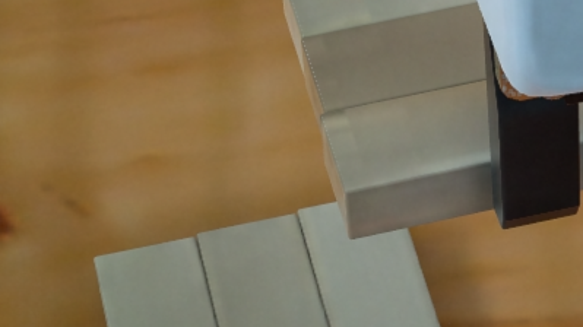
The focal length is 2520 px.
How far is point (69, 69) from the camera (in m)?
0.653
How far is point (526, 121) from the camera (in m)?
0.492
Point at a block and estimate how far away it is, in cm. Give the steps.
Position in the image: (162, 292)
Edge pixels: (106, 326), (211, 305)
Size in the image = sqrt((211 - 106)^2 + (326 - 305)^2) = 107 px
Physical size: about 2.4 cm
Depth = focal length * physical size / size in the image = 2520 * 2.4 / 107 = 56.5 cm
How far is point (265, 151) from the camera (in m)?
0.630
